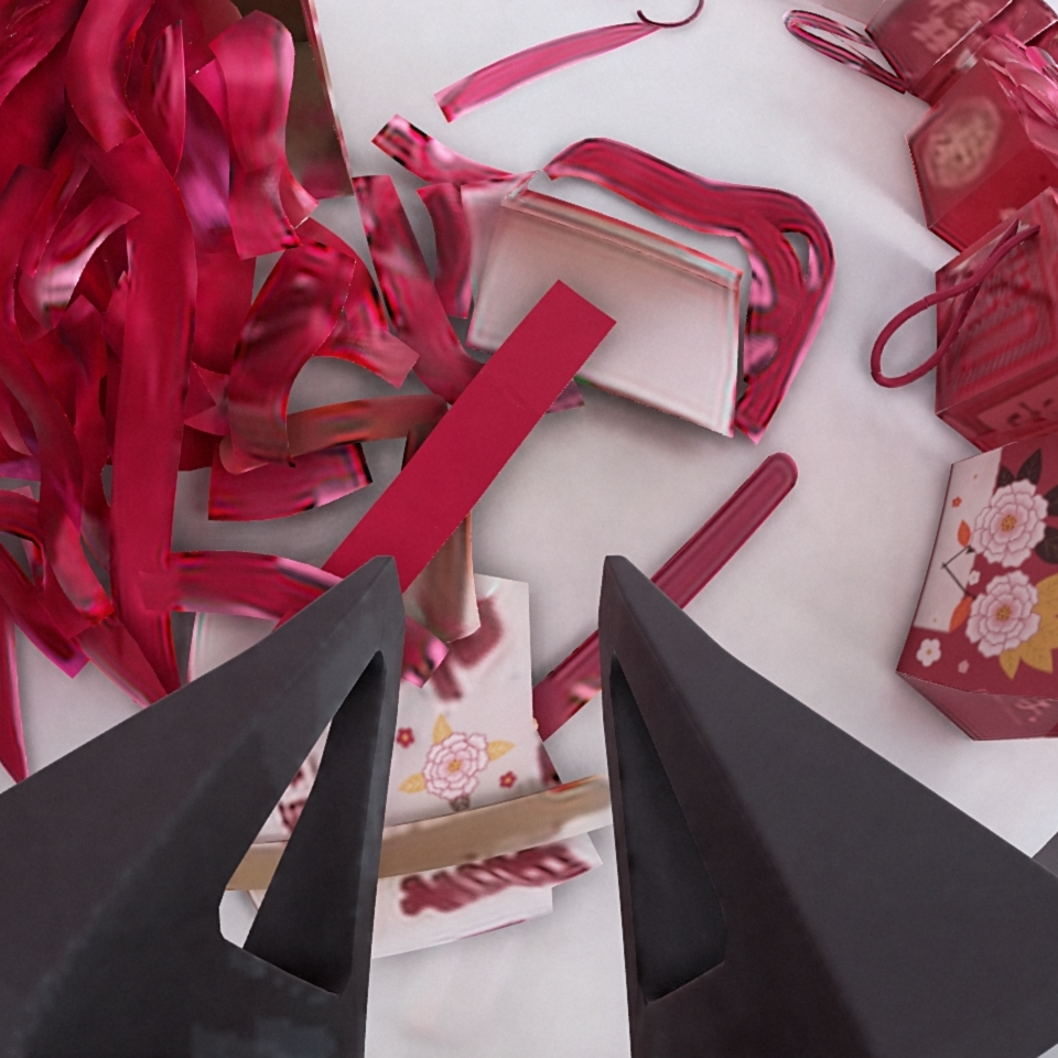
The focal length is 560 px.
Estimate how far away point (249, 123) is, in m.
0.098
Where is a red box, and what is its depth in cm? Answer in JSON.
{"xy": [1015, 141], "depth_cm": 15.3}
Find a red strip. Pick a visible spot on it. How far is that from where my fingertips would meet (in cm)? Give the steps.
Where the fingertips would meet: pixel (499, 587), depth: about 8.8 cm
Red strip: pixel (553, 352), depth: about 14.2 cm
Forward = object depth - fingertip depth = 14.2 - 8.8 = 5.4 cm
Right of the fingertips: about 1.1 cm
Down from the fingertips: about -5.6 cm
Straight-line distance = sqrt(forward^2 + right^2 + down^2) = sqrt(5.4^2 + 1.1^2 + (-5.6)^2) = 7.9 cm
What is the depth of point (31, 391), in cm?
9.8
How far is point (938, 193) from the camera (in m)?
0.217
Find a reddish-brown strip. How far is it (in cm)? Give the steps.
Location: (455, 608)
Opposite edges: (413, 581), (472, 576)
Size in the image = sqrt((472 - 413)^2 + (581 - 576)^2) = 59 px
Real size: about 1.5 cm
Depth = focal length * real size / size in the image = 560 * 1.5 / 59 = 14.2 cm
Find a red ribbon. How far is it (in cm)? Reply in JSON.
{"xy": [143, 452], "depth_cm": 11.8}
